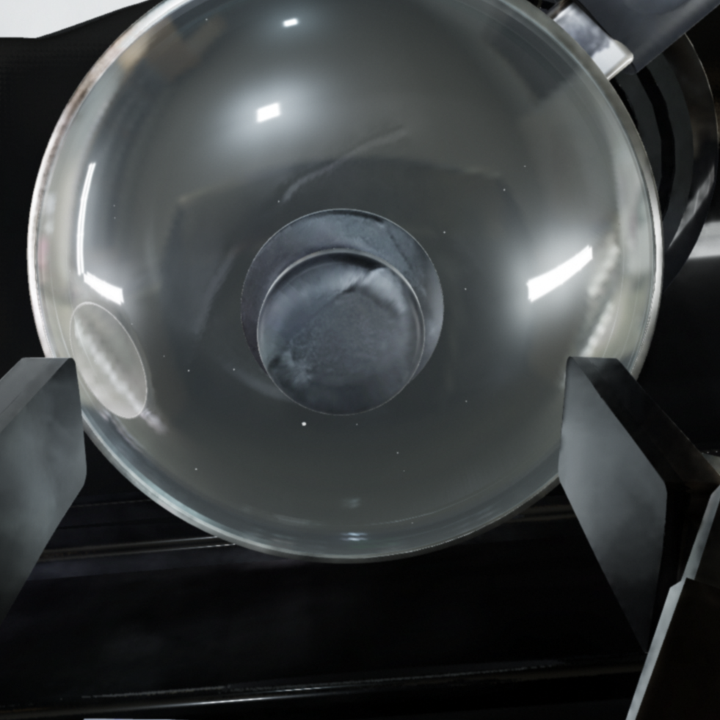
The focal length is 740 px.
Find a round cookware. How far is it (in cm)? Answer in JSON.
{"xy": [213, 231], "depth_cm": 20.0}
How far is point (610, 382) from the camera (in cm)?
10.1
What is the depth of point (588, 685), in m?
0.267
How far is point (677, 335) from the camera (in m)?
0.333
